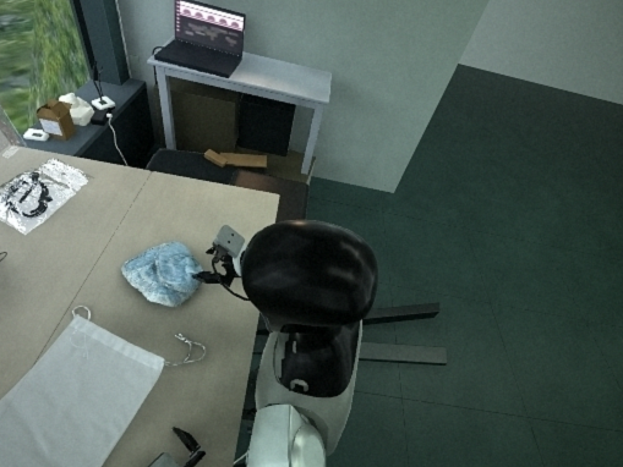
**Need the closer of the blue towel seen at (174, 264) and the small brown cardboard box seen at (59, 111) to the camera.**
The blue towel.

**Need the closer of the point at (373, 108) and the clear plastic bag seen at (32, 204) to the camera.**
The clear plastic bag seen at (32, 204).

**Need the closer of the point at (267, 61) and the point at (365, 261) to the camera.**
The point at (365, 261).

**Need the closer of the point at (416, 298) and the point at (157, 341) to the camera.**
The point at (157, 341).

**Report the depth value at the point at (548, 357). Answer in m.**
Roughly 1.79 meters.

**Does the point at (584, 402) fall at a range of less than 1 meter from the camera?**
Nope.

